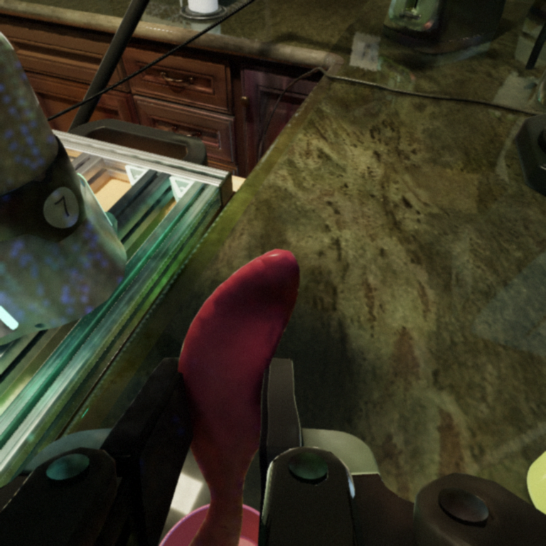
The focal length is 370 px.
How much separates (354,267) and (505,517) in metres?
0.39

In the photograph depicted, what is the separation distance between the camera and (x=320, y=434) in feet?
0.22

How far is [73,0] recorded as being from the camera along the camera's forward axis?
3.411ft

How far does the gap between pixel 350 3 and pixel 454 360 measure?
3.663ft

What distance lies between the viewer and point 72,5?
1011mm

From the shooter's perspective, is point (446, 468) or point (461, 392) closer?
point (446, 468)

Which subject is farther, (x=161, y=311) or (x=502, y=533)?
(x=161, y=311)

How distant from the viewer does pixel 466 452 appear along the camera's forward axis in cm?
29.9

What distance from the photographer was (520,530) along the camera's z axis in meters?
0.04

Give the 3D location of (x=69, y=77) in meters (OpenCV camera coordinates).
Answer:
(-0.645, -0.621, 1.167)

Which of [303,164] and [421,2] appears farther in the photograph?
[421,2]

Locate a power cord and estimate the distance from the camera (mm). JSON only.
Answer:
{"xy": [411, 94], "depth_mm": 698}

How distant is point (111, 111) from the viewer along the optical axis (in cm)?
121.7

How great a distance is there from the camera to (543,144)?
522 millimetres

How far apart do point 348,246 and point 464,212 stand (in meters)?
0.17

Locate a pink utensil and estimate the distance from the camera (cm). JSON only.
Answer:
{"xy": [252, 330], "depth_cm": 8.1}

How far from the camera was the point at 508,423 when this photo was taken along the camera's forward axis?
1.033 feet

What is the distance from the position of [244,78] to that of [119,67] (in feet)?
1.32

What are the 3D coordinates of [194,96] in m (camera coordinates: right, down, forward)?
(-0.223, -0.501, 1.044)
